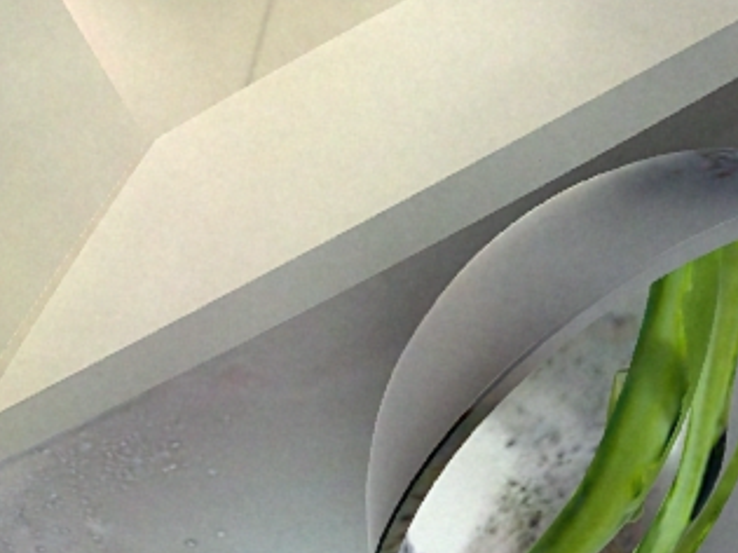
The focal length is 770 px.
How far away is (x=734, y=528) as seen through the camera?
0.696 ft

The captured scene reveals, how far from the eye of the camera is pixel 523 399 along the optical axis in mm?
195

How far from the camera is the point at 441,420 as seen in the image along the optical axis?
123 millimetres

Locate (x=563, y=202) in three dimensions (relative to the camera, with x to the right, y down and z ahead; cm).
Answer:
(3.7, -1.4, 14.2)

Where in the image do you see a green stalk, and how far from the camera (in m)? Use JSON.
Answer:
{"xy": [685, 308], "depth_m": 0.144}

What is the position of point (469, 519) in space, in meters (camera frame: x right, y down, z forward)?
(0.028, 0.068, 0.206)

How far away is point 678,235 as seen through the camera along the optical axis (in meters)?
0.11

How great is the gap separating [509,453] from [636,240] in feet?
0.33

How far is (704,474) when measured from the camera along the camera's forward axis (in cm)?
18.5

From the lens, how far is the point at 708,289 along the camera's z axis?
0.15 metres

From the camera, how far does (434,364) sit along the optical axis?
5.34 inches

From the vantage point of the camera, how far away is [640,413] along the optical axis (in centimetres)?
14.8
